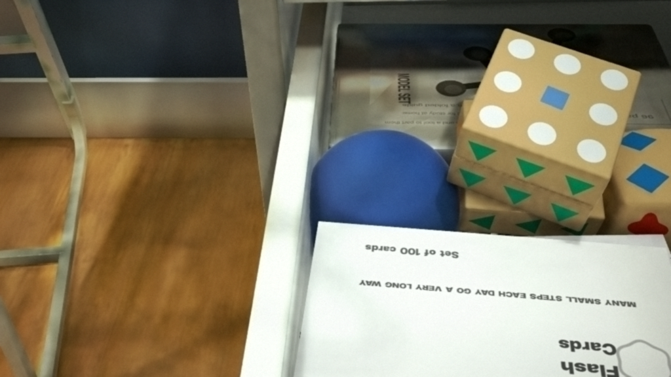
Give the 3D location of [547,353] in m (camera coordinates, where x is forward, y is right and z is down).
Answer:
(0.288, 0.070, 0.055)

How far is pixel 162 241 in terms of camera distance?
1.153 meters

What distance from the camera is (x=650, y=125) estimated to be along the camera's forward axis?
39.4cm

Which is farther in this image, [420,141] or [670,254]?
[420,141]

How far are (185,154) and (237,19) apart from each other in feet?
0.738

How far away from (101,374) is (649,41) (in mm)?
741

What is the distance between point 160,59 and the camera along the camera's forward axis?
4.128 feet

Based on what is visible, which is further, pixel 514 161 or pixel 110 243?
pixel 110 243

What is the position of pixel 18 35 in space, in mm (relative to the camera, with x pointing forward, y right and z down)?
(1172, -429, -207)

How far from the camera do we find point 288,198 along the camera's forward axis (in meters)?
0.328

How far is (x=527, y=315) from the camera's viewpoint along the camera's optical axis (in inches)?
11.80

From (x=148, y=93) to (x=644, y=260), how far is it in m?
1.053

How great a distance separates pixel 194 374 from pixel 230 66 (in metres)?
0.479

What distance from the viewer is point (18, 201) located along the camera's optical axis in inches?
48.52

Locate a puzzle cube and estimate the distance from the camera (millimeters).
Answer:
(508, 147), 315 millimeters

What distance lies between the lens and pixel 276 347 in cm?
27.2

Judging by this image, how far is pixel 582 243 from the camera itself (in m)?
0.326

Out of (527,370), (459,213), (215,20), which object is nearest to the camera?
(527,370)
